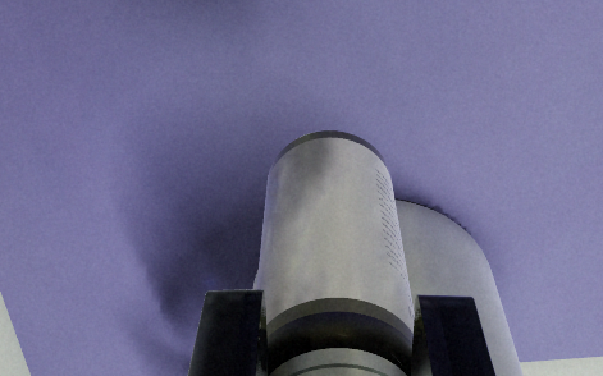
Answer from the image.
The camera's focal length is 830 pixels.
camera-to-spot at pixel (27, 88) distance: 25.4 cm
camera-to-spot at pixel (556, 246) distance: 27.7 cm
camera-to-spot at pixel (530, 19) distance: 24.0 cm
